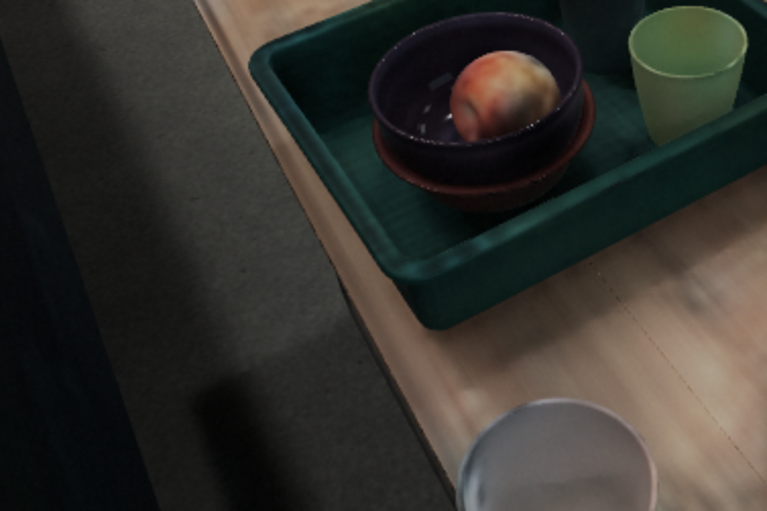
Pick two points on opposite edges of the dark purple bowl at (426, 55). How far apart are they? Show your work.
Real size ≈ 14.3 cm
Edges: (368, 98), (583, 98)
Size in the image = 583 − 368 = 215 px
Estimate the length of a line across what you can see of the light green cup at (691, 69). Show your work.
Real size ≈ 7.4 cm
Edges: (635, 84), (744, 57)
Size in the image = √((744 − 635)² + (84 − 57)²) = 112 px
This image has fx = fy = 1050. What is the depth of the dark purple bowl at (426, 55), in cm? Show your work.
Depth = focal length × real size / size in the image = 1050 × 14.3 / 215 = 69.8 cm
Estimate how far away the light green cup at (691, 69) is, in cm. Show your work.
Depth = focal length × real size / size in the image = 1050 × 7.4 / 112 = 69.4 cm
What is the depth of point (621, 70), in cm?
81.2
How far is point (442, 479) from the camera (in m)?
1.060
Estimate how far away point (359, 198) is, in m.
0.640
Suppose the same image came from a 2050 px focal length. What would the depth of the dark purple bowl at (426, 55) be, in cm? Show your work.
Depth = focal length × real size / size in the image = 2050 × 14.3 / 215 = 136.3 cm
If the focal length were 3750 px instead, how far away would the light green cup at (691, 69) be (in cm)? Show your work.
Depth = focal length × real size / size in the image = 3750 × 7.4 / 112 = 247.8 cm
